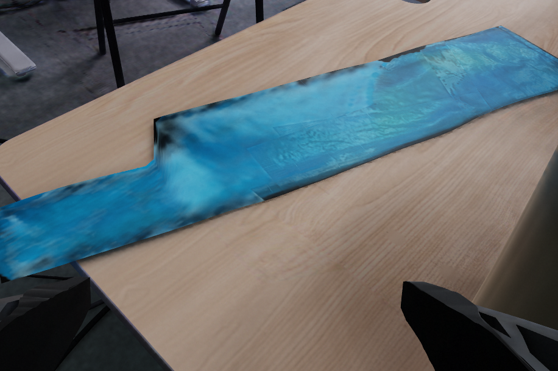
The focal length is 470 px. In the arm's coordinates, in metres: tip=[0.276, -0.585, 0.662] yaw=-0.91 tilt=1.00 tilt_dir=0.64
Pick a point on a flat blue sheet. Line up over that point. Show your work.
Flat blue sheet: at (437, 81)
Spot straight below the gripper: below the picture
Offset right in the picture ≈ 0.194 m
Offset up in the picture ≈ 0.347 m
Picture right, in the arm's axes = (cos(yaw), sin(yaw)) = (cos(-0.91), sin(-0.91)) = (0.614, -0.790)
Picture up, in the arm's axes = (-sin(yaw), cos(yaw)) = (0.790, 0.614)
Move = offset right × picture right + offset up × picture up = 0.194 × (0.614, -0.790) + 0.347 × (0.790, 0.614) = (0.393, 0.060) m
New position = tip + move = (0.276, -0.585) + (0.393, 0.060) = (0.669, -0.525) m
Distance to move = √(0.393² + 0.060²) = 0.398 m
Lined up before the move (within 0.02 m)? 0.398 ≥ 0.02, so no
